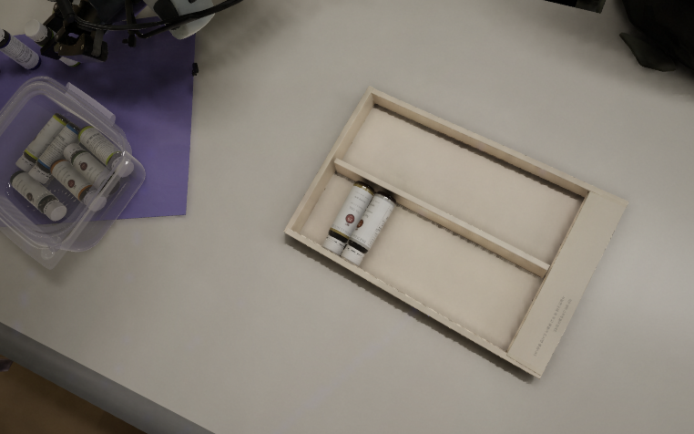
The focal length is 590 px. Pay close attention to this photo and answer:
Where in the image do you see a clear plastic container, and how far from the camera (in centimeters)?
(55, 128), 65.9 centimeters

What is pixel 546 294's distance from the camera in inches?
21.45

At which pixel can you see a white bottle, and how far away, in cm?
[349,217], 60.3 cm

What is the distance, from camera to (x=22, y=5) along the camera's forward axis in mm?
798

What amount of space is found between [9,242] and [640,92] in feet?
2.39

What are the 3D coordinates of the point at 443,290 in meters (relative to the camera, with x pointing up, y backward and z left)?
(-0.073, -0.591, -0.097)

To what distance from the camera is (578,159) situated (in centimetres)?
59.6

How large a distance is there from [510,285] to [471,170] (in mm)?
124

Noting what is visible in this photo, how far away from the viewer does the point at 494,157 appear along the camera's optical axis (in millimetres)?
612

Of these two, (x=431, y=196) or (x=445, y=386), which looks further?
(x=431, y=196)

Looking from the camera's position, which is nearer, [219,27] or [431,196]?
[431,196]

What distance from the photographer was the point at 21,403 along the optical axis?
1.45 meters

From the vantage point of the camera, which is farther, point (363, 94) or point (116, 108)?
point (116, 108)

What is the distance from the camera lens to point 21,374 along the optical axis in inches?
57.64

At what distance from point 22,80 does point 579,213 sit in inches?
27.28

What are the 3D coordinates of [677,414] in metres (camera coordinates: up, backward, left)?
(-0.175, -0.525, -0.292)

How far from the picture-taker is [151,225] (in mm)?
677

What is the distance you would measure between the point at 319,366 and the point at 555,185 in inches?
11.78

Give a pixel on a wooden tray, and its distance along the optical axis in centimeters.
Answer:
(449, 226), 59.6 centimeters

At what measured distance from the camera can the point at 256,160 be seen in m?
0.67
